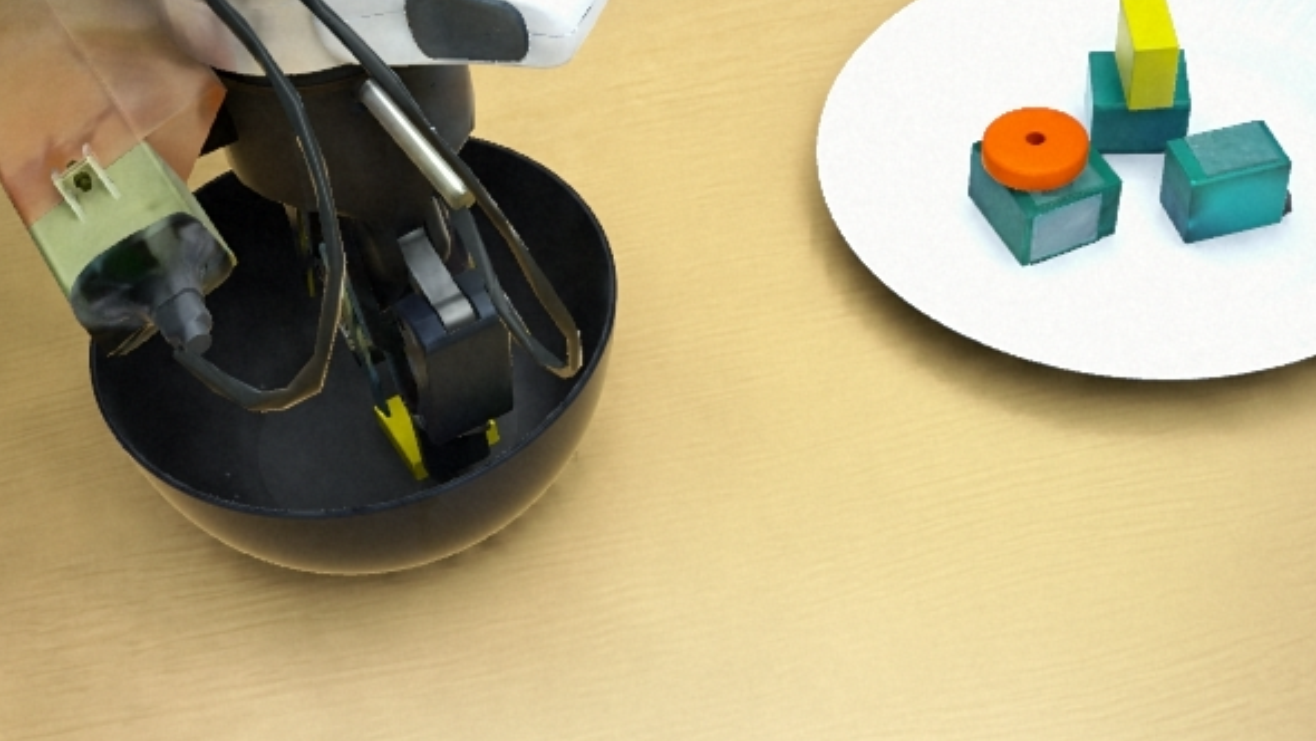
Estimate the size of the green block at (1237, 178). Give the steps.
True size ≈ 4.6 cm
Opposite edges: (1160, 196), (1291, 166)
Apparent size = √((1291 − 1160)² + (196 − 166)²) = 134 px
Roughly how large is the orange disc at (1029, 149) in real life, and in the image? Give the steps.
True size ≈ 3.6 cm
Opposite edges: (981, 149), (1087, 149)
Apparent size = 1087 − 981 = 106 px
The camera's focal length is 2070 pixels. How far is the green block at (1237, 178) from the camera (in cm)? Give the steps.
Distance = focal length × true size / apparent size = 2070 × 4.6 / 134 = 71.1 cm
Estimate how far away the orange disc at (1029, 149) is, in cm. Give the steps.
Distance = focal length × true size / apparent size = 2070 × 3.6 / 106 = 70.3 cm
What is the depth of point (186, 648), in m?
0.667
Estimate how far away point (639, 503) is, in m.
0.681
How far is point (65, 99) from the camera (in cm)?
54.2
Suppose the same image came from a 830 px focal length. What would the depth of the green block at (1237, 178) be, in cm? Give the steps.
Distance = focal length × true size / apparent size = 830 × 4.6 / 134 = 28.5 cm
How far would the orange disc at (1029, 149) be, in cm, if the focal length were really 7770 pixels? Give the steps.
Distance = focal length × true size / apparent size = 7770 × 3.6 / 106 = 263.9 cm
